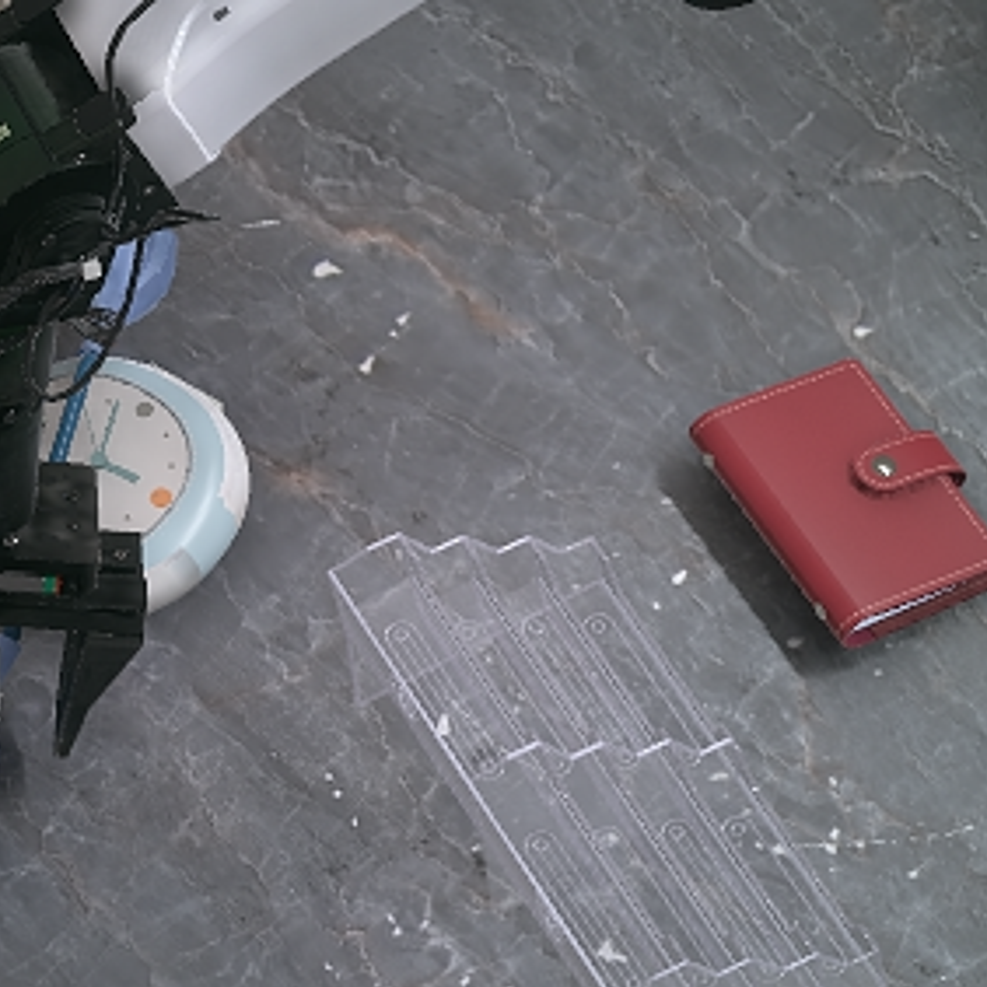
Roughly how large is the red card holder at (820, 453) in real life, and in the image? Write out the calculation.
True span ≈ 10.8 cm
Edge pixels: (775, 385), (942, 612)
Apparent span = √((942 − 775)² + (612 − 385)²) = 282 px
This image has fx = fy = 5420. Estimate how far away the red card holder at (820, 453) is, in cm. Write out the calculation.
Distance = focal length × true span / apparent span = 5420 × 10.8 / 282 = 207.6 cm
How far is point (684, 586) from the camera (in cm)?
199.6
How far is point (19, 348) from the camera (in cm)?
183.5
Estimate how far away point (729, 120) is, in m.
2.103
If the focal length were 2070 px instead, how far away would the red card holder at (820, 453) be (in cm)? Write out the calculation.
Distance = focal length × true span / apparent span = 2070 × 10.8 / 282 = 79.3 cm
